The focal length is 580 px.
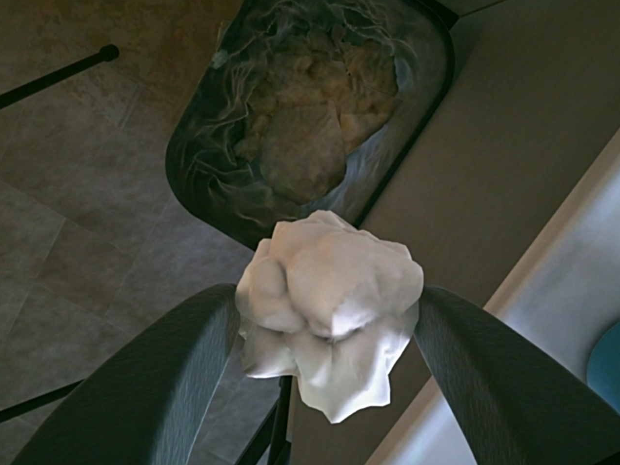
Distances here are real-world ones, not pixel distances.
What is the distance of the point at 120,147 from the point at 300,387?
99.0 cm

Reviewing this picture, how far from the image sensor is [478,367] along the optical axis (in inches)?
4.81

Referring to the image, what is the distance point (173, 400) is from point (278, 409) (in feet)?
3.022

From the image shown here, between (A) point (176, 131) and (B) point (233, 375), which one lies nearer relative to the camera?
(A) point (176, 131)

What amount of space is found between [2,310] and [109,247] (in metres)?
0.269

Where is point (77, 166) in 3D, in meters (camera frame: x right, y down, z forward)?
(-0.431, -0.123, 1.082)

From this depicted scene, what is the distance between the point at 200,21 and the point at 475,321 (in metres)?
0.971

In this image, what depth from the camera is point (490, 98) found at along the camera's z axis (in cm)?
51.8

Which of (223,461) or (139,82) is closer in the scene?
(139,82)

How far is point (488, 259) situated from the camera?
13.67 inches

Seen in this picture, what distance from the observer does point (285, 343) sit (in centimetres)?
15.3

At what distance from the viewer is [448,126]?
0.602 meters

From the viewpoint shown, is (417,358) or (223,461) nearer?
(417,358)

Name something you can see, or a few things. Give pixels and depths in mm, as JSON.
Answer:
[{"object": "crumpled rubbish", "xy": [312, 144], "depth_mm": 866}]

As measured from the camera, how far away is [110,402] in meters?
0.105

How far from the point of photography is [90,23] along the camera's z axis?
1.011 metres

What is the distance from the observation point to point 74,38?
1020mm

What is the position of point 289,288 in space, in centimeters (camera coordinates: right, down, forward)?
(-0.5, 1.4, 15.1)
